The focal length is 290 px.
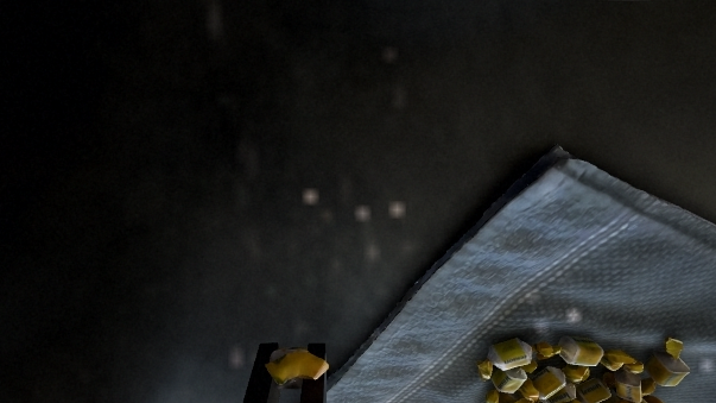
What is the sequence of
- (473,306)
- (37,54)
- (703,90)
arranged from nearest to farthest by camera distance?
(37,54) → (703,90) → (473,306)

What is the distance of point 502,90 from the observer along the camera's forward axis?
0.433 feet

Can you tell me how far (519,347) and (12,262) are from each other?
32.6 centimetres

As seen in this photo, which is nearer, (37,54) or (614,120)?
(37,54)

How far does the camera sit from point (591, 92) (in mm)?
135

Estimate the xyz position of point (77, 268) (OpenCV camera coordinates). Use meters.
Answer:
(-0.178, 0.042, 0.161)

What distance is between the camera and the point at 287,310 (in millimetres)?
189

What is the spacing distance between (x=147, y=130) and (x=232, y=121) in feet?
0.135

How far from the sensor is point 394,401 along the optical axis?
0.796 ft

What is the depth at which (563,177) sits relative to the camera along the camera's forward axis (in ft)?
0.471

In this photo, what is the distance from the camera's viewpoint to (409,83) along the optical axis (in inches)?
5.00

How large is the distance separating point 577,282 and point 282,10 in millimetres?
210

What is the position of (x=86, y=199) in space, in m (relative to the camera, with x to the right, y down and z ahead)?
(-0.148, -0.001, 0.140)

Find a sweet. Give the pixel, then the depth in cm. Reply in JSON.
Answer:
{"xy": [290, 373], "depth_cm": 8.4}

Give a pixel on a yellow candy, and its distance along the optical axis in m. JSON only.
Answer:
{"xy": [676, 370], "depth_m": 0.204}

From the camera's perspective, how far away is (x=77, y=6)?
0.335 ft

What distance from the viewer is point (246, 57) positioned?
0.381ft

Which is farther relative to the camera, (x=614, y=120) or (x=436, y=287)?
(x=436, y=287)

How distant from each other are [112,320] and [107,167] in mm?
125
